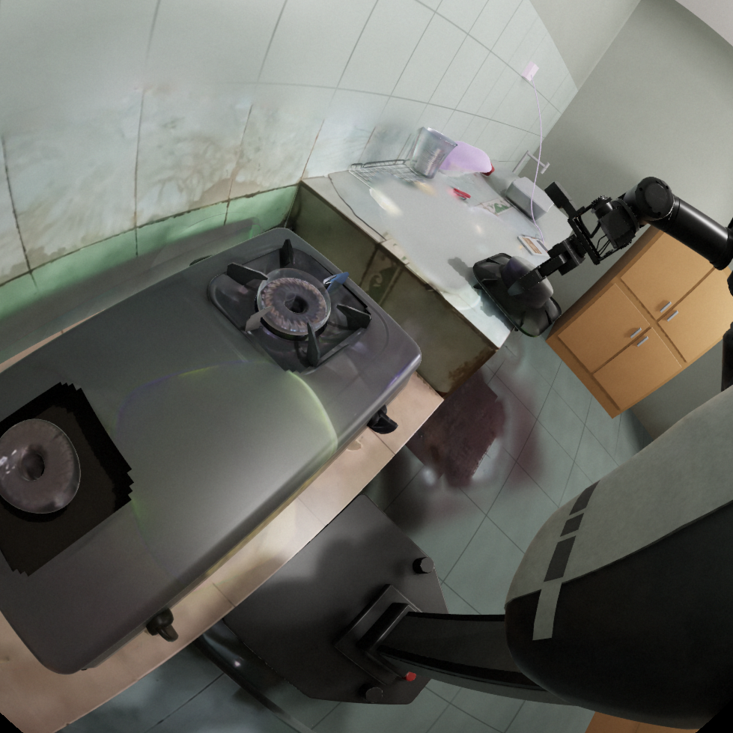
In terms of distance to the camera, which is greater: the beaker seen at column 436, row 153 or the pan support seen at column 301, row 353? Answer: That's the beaker.
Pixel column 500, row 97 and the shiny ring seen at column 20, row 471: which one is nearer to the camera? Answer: Going with the shiny ring seen at column 20, row 471.
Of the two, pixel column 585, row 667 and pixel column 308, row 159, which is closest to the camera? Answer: Going with pixel column 585, row 667.
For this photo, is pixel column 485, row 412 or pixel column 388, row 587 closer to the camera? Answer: Pixel column 388, row 587, I think.
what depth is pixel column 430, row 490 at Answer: Pixel column 430, row 490 sits about 1.507 meters away.
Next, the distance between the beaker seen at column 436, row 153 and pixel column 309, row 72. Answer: Around 0.588 meters.
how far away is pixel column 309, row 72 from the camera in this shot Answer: Estimated at 0.489 meters.
